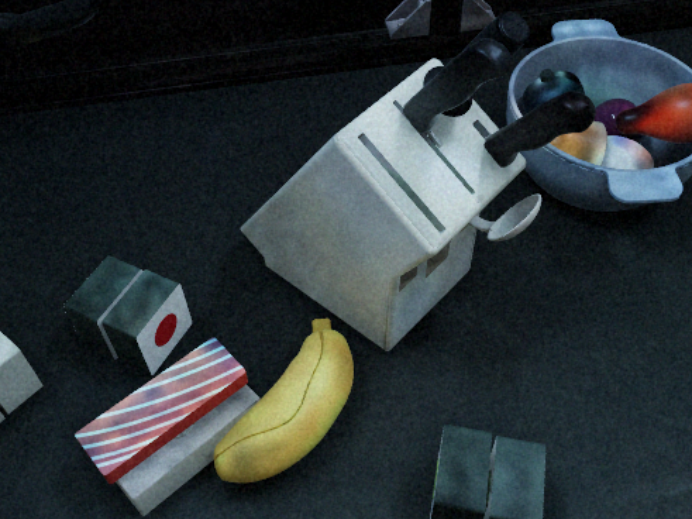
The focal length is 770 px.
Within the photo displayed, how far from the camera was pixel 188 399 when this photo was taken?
0.354 m

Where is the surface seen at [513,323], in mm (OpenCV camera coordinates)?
(91, 35, 417)

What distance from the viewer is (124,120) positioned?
52.5 centimetres

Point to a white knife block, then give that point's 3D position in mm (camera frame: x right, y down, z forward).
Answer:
(391, 212), at (19, -19, 318)

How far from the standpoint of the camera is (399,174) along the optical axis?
32.0 cm

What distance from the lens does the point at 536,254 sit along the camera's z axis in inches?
17.56

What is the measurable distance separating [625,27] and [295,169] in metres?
0.277

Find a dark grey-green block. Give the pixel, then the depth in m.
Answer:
(464, 453), 0.332 m

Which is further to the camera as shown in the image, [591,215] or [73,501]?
[591,215]

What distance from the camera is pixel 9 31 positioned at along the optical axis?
0.133m

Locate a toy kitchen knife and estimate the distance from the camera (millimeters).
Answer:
(458, 71), 295 millimeters

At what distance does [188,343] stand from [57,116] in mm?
216

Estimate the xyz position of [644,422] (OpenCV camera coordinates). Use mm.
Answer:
(147, 80, 379)

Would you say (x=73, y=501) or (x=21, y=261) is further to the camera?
(x=21, y=261)

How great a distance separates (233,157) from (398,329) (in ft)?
0.585

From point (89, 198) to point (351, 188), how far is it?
22.3cm

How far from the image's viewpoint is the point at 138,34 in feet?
1.746

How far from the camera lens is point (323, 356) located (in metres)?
0.369

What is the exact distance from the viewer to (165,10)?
1.704 feet

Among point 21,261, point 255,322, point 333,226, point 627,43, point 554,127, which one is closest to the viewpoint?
point 554,127

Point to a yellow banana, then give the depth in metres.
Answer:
(268, 440), 0.344 metres

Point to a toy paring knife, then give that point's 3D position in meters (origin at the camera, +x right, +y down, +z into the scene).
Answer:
(572, 103), at (0.086, -0.059, 0.294)
